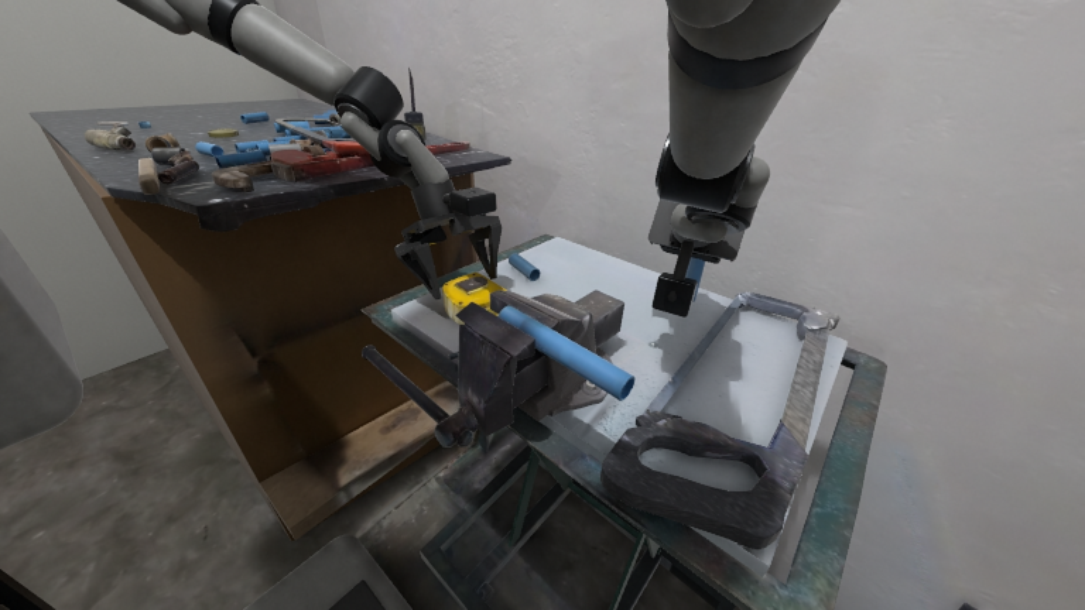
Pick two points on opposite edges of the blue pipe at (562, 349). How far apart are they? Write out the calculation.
Actual span ~ 13.2 cm
Endpoints: (500, 312), (630, 390)
Span in the image = sqrt((630 - 500)**2 + (390 - 312)**2) = 152 px
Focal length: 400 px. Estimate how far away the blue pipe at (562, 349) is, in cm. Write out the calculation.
Distance = focal length * actual span / span in the image = 400 * 13.2 / 152 = 34.7 cm
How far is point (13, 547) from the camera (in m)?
1.01
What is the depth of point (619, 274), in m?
0.70
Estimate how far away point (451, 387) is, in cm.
118.3
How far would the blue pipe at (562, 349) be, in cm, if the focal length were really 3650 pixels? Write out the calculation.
Distance = focal length * actual span / span in the image = 3650 * 13.2 / 152 = 317.0 cm
